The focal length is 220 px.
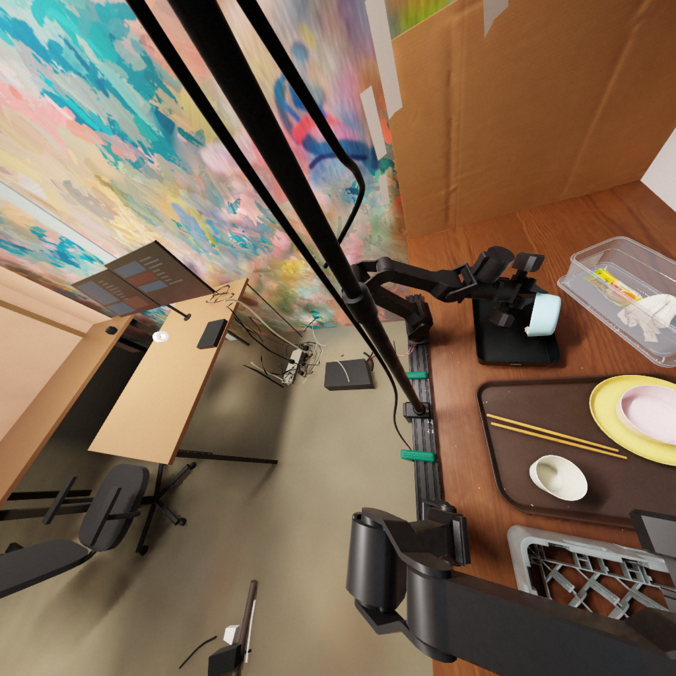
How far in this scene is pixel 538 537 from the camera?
40.3 centimetres

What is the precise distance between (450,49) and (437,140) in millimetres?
192

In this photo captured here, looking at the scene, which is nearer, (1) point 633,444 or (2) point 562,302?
(1) point 633,444

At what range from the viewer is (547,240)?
784 millimetres

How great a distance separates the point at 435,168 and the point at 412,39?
12.78 inches

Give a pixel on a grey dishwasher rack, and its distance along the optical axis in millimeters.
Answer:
[523,577], 402 millimeters

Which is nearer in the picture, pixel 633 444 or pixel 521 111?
pixel 633 444

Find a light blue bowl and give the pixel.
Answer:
[542, 317]

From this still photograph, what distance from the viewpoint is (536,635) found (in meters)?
0.150

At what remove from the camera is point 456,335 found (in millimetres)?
744

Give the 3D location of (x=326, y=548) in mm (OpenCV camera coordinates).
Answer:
(-64, 1166, 1204)

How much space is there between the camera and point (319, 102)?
2.401 ft

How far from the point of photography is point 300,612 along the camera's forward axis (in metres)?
1.117

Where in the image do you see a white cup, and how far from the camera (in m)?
[568,482], 0.460 m

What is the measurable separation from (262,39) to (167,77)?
1178 mm

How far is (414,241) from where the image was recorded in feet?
3.442

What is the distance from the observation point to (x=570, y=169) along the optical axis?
0.757m

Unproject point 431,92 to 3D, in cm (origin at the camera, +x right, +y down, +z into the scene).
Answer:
(27.5, -72.5, 64.2)

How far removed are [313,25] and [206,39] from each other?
89.2 cm
